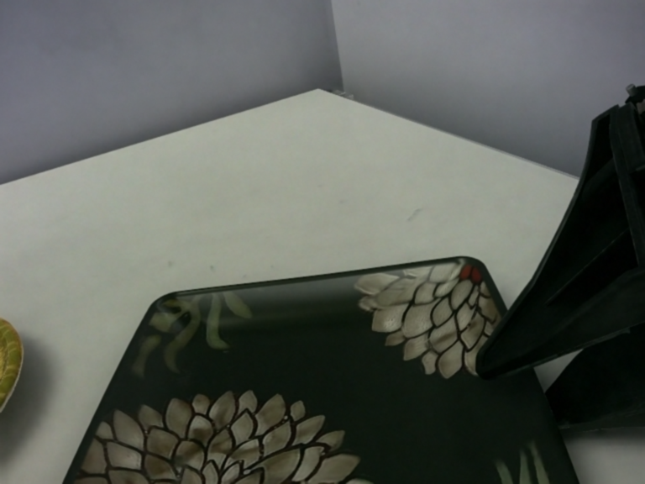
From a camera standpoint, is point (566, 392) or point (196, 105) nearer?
point (566, 392)

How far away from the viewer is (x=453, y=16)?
0.59 metres

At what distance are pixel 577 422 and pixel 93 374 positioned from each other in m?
0.25

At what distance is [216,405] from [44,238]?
0.29 m

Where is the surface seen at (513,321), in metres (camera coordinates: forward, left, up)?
(0.241, -0.078, -0.032)

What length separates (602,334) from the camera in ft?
0.67

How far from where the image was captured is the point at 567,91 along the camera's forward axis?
50.7 centimetres

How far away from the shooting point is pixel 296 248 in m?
0.43

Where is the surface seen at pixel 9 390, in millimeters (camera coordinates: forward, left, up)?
(298, 157, -74)

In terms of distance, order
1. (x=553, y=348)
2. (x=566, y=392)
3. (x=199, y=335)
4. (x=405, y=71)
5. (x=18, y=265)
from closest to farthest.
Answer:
(x=553, y=348)
(x=566, y=392)
(x=199, y=335)
(x=18, y=265)
(x=405, y=71)

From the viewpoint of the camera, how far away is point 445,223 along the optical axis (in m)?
0.43

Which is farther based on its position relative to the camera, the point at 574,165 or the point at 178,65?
the point at 178,65

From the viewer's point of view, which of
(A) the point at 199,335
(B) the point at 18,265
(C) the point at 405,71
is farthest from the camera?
(C) the point at 405,71

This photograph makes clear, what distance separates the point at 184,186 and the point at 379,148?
19.0cm

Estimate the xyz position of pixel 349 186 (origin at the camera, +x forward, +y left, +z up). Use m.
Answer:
(0.508, -0.023, 0.048)

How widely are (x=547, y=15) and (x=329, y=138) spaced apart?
0.23 m

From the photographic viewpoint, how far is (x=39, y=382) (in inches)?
13.28

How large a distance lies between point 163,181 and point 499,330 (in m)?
0.42

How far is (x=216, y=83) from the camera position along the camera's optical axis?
72.9 cm

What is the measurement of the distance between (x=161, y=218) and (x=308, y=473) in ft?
1.02

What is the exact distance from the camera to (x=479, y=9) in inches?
21.97

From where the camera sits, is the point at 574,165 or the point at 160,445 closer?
the point at 160,445

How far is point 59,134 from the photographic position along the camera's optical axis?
0.66m
